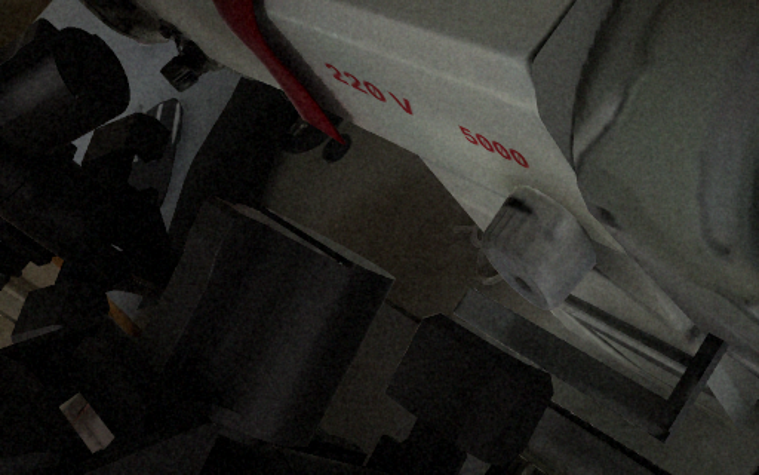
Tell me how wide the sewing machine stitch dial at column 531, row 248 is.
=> 3.9 cm.
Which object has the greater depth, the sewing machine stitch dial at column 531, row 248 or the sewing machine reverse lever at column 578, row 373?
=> The sewing machine reverse lever.
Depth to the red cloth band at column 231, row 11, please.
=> 41.9 cm.
